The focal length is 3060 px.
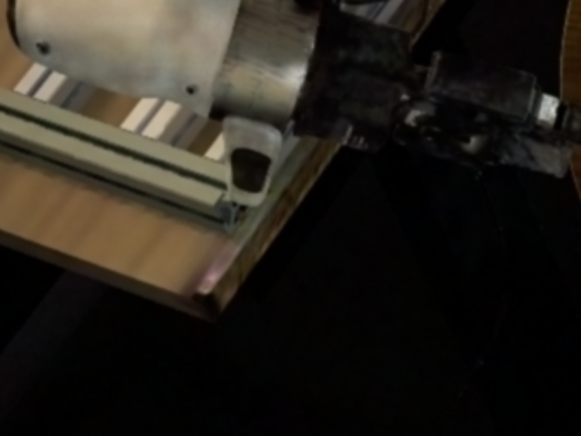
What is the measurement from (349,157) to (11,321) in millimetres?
987

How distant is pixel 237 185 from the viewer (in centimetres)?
179.5

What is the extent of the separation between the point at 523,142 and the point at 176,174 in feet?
1.748

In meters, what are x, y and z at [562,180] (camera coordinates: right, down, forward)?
(0.300, -0.042, 3.368)

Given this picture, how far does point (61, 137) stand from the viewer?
7.808ft

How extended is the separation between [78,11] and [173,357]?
66.10 inches

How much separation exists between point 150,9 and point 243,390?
5.326 ft

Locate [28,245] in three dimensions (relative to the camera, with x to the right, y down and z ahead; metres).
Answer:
(-0.203, 0.021, 2.385)

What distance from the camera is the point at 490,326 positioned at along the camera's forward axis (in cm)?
266.8

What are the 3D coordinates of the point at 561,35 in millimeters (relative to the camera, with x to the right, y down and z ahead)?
(311, -210, 3507)

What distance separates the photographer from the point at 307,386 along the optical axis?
3.302 metres

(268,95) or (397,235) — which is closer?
(268,95)

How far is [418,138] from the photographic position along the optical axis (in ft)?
6.008

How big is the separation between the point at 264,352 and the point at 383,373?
0.487 ft

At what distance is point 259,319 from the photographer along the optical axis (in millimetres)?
3385

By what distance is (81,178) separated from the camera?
2.387m

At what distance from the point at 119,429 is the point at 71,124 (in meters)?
1.012

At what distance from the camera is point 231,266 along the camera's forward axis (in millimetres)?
2294

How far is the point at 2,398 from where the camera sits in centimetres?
343.5
